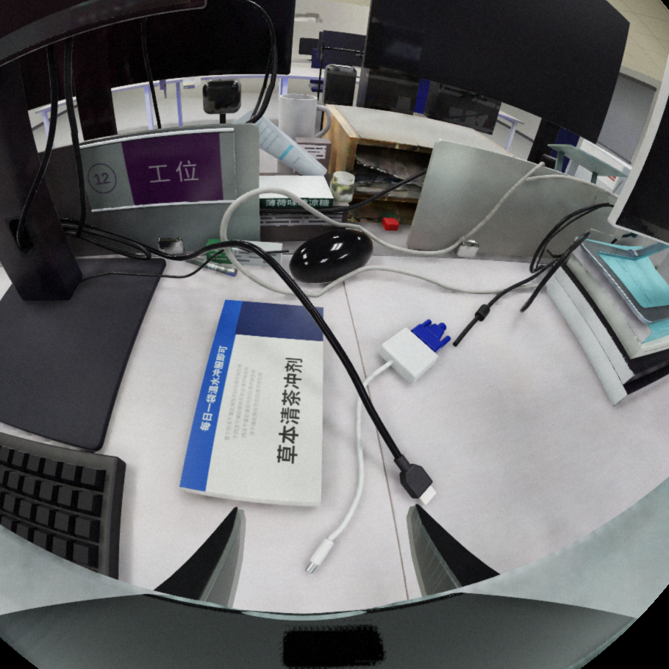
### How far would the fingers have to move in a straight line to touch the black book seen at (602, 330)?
0.420 metres.

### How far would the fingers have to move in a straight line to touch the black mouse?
0.277 metres.

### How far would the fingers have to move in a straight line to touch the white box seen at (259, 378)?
0.156 metres.

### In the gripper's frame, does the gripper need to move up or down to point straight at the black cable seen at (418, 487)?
Down.

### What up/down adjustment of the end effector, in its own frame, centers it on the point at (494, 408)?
Down 0.065 metres.

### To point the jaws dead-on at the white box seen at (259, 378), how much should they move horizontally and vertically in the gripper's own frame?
Left 0.047 metres, down 0.020 metres.

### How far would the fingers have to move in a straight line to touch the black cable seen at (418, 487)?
0.136 metres.

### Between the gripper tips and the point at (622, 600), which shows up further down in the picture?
The point at (622, 600).

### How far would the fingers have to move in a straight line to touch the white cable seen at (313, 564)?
0.111 metres.

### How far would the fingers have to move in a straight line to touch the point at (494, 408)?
0.237 metres.

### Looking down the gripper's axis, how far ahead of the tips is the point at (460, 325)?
0.241 metres.

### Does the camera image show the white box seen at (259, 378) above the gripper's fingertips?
Yes.

